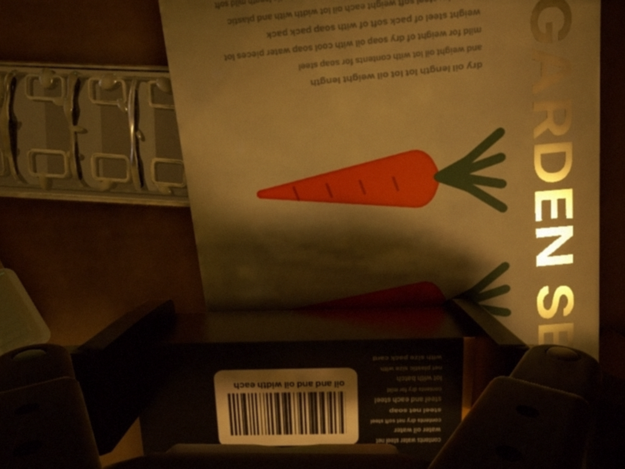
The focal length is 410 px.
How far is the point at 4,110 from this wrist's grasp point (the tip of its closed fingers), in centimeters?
11.6

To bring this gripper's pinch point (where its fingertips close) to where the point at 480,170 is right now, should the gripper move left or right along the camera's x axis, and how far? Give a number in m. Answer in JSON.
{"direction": "right", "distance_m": 0.045}

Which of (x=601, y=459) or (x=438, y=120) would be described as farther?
(x=438, y=120)

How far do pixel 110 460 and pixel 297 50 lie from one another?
0.545 ft

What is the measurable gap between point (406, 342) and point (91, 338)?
0.068 m

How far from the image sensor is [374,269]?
11.3 cm

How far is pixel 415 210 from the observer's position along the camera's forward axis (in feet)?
0.359

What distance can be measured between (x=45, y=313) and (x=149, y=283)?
0.135 ft

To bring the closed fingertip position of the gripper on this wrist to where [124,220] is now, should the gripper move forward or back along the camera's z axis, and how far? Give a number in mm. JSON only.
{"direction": "forward", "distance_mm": 23}

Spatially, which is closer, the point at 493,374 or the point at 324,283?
the point at 493,374

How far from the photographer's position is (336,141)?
0.108 m

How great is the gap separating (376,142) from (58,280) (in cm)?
12.8

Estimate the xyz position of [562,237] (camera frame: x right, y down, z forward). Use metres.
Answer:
(0.068, 0.001, 0.108)

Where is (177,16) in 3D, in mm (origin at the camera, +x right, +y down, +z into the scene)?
(-34, -55, 105)

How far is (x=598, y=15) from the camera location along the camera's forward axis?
0.099 meters

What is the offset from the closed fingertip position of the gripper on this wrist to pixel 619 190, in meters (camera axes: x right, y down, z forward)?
(0.101, -0.042, 0.001)

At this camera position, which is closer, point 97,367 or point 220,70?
point 97,367

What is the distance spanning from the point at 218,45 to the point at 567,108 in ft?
0.300

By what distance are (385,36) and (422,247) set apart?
5.6cm

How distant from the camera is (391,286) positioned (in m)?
0.113

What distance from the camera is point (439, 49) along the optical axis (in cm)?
10.2

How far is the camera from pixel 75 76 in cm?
13.0

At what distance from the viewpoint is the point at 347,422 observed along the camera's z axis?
0.098 m

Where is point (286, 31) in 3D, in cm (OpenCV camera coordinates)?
(-0.7, -5.1, 10.4)

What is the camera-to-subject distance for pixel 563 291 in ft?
0.361
